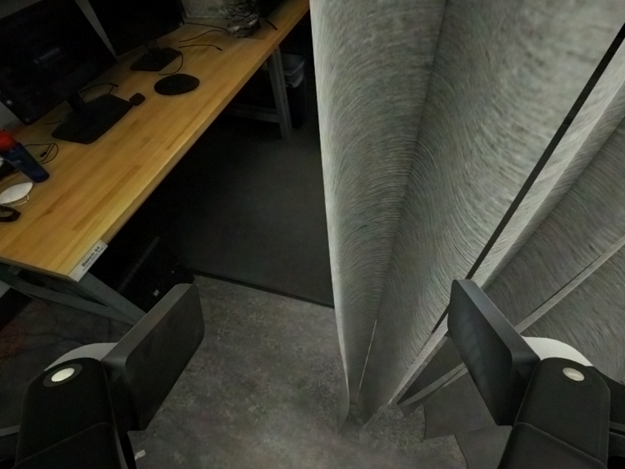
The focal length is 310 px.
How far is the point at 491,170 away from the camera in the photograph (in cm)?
14.8

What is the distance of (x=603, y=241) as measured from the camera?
24.8 cm

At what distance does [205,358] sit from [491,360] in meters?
1.783

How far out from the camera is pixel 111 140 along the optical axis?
156.1 centimetres

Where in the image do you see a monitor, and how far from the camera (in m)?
(31, 80), 1.413 m

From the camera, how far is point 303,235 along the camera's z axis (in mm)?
2041

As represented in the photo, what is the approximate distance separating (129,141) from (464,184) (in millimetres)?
1718

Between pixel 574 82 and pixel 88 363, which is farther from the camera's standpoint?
pixel 574 82

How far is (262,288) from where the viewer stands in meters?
1.844

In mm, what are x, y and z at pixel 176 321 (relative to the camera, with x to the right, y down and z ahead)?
(-39, 25, 94)

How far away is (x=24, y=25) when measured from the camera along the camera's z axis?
138.2 centimetres

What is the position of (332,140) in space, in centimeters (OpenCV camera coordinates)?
(1.3, -5.7, 18.6)

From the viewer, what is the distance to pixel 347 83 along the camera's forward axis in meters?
0.191

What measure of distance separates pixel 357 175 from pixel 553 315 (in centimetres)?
45.6

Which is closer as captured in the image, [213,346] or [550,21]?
[550,21]

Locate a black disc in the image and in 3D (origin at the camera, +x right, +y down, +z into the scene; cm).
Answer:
(191, 86), at (-66.1, -82.7, 179.2)

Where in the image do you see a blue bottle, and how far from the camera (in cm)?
[9,153], 128.3 cm

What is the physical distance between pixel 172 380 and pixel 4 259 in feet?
5.092

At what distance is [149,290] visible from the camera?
1.600 meters

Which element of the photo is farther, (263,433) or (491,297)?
(263,433)
